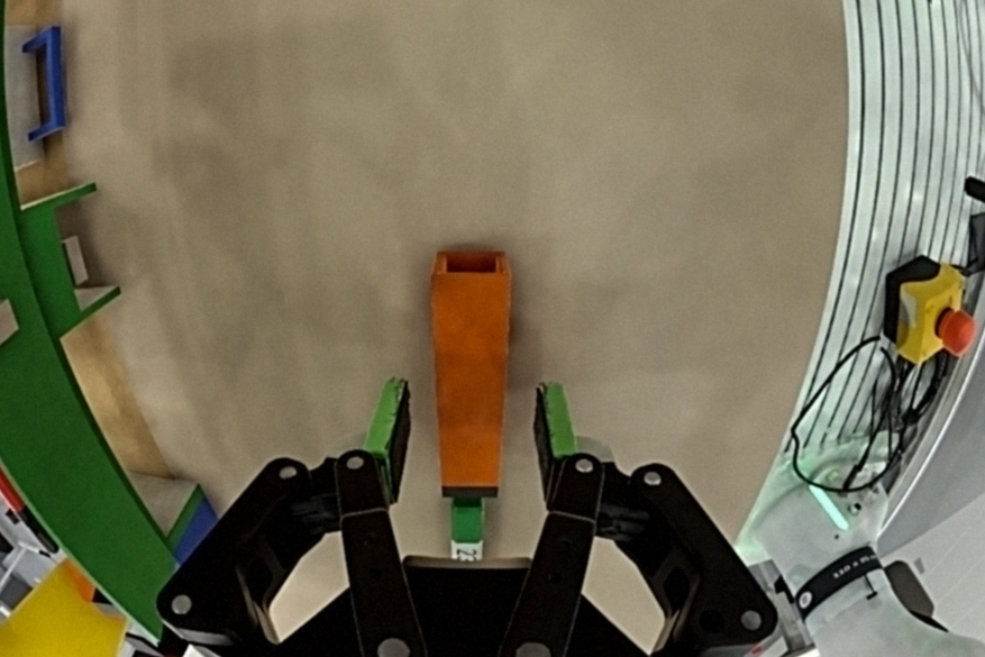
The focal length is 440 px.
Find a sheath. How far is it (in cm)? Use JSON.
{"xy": [466, 326], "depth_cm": 13.9}
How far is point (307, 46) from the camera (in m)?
0.118
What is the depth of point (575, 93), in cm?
12.5
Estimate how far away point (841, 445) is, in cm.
37.2
